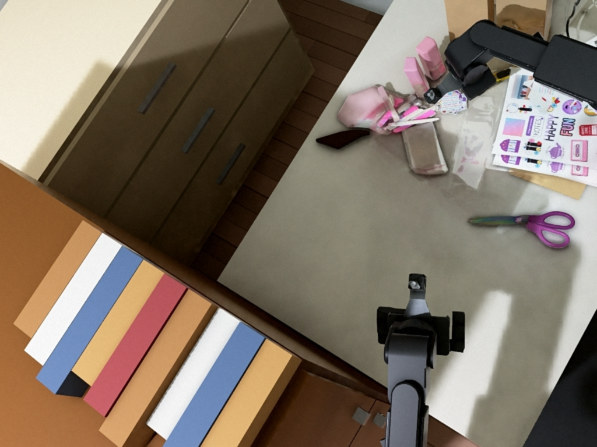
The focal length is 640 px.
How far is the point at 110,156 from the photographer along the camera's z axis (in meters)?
1.708

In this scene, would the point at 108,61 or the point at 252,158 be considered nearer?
the point at 108,61

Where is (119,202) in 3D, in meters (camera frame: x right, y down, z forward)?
(-0.507, -0.060, 1.820)

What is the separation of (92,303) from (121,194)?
2.987ft

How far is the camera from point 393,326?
1.029m

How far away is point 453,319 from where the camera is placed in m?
1.069

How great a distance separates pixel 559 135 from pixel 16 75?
4.450ft

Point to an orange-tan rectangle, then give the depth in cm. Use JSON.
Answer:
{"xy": [72, 254], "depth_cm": 98.9}

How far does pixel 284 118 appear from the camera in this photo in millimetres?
2393

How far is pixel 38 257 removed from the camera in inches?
42.77

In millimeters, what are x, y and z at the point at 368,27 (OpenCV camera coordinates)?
(264, -740, 2413)

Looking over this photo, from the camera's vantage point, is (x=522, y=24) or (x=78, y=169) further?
(x=78, y=169)

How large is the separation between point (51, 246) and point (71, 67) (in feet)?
2.408

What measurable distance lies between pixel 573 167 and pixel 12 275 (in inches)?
42.77

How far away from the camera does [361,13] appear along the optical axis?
2.443 m

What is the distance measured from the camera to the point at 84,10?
1.701m

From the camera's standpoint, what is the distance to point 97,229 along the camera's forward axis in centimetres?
101.1

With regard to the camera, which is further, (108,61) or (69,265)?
(108,61)
